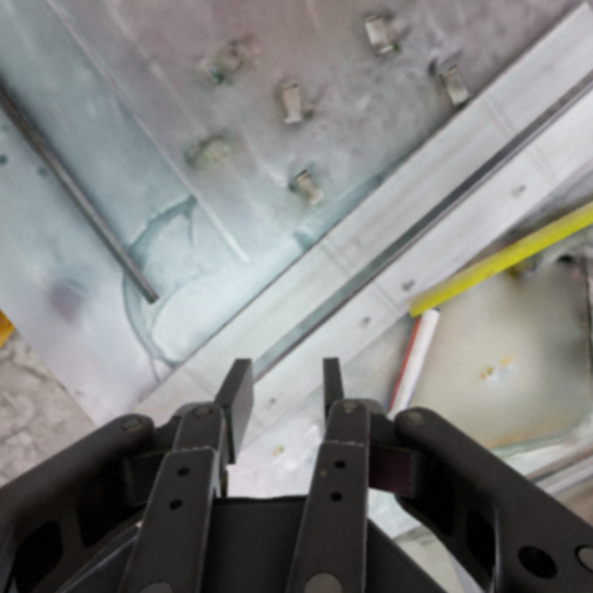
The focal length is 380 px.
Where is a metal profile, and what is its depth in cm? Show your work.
Position in the image: (330, 259)
Edges: (354, 206), (388, 246)
Size in the image = sqrt((388 - 354)**2 + (246 - 206)**2) = 52 px
Real size ~ 2.6 cm
Depth = focal length * real size / size in the image = 380 * 2.6 / 52 = 19.0 cm
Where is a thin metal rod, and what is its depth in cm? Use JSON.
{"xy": [91, 218], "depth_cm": 18.6}
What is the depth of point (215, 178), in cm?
18.8
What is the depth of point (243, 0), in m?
0.17
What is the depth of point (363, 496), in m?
0.07
